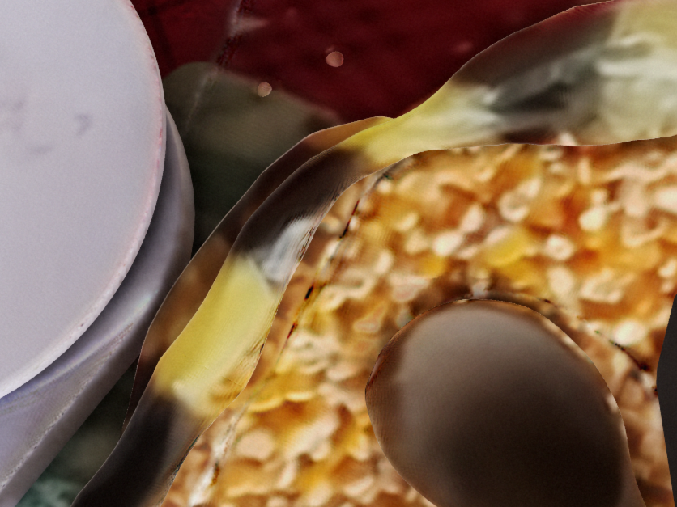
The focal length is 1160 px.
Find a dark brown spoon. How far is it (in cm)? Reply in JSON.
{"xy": [504, 418], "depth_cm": 27.2}
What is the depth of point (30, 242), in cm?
28.2
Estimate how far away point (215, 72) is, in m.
0.333
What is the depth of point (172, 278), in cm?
30.3
